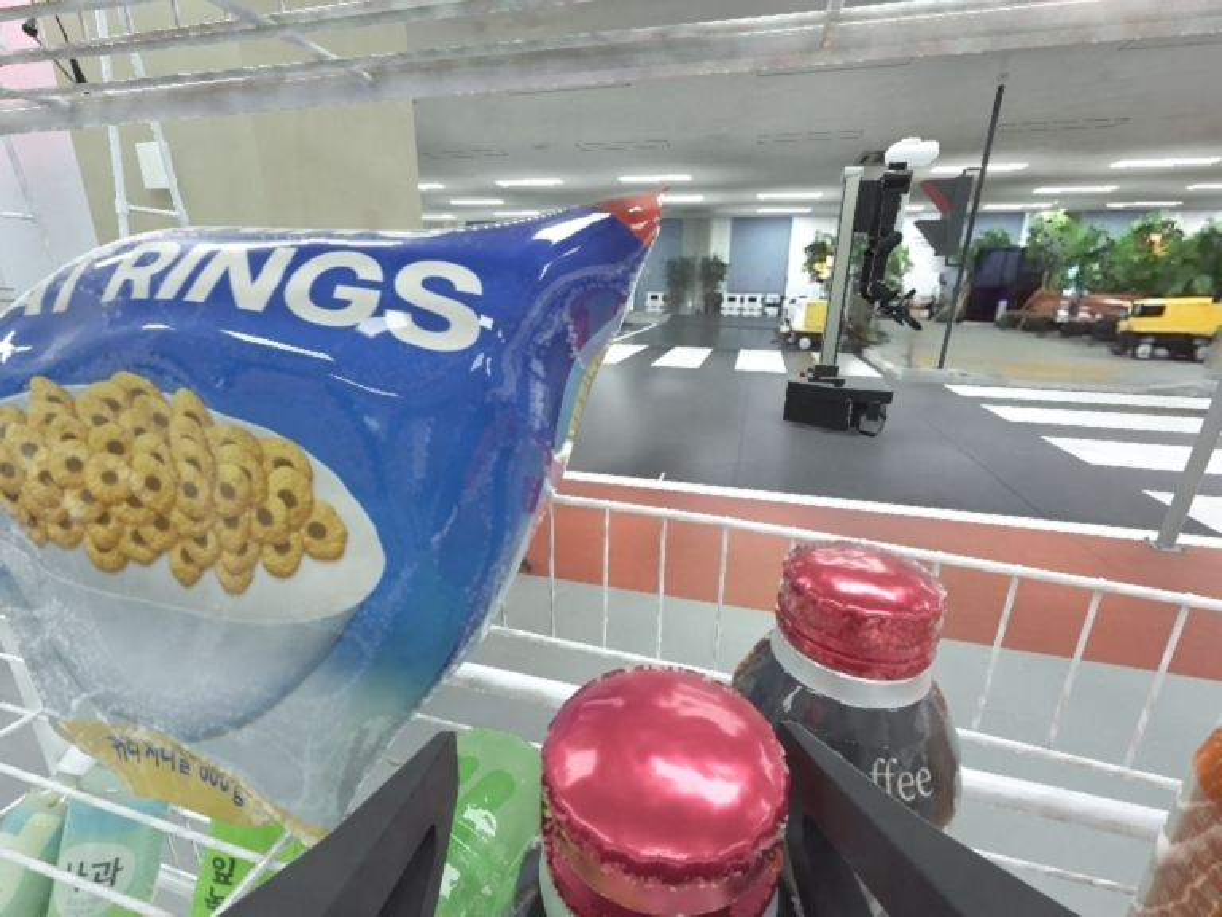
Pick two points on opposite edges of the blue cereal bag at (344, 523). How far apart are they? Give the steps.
True size ≈ 17.8 cm
Endpoints: (320, 229), (366, 776)
Size in pixels = √((366 - 320)² + (776 - 229)²) = 549 px
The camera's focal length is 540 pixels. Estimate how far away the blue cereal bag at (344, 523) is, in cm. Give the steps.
Depth = focal length × true size / size in pixels = 540 × 17.8 / 549 = 17.5 cm
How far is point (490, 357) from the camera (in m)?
0.14
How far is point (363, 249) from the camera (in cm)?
15.7
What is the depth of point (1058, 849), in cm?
84.8
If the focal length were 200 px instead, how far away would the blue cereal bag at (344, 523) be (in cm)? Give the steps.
Depth = focal length × true size / size in pixels = 200 × 17.8 / 549 = 6.5 cm
